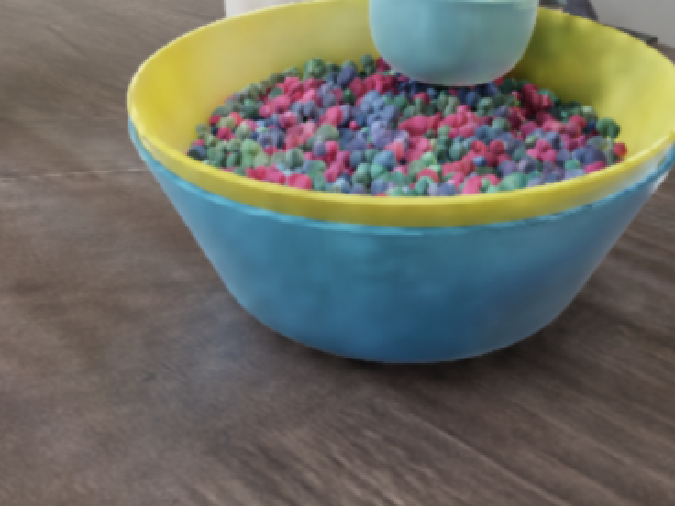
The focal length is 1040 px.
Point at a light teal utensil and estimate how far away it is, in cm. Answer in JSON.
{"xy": [468, 41], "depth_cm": 34.6}
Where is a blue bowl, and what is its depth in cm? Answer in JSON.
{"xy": [336, 301], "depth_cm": 28.9}
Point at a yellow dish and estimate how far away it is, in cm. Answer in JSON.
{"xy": [652, 129], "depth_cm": 32.3}
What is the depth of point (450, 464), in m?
0.280
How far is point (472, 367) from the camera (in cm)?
31.8
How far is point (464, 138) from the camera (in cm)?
34.9
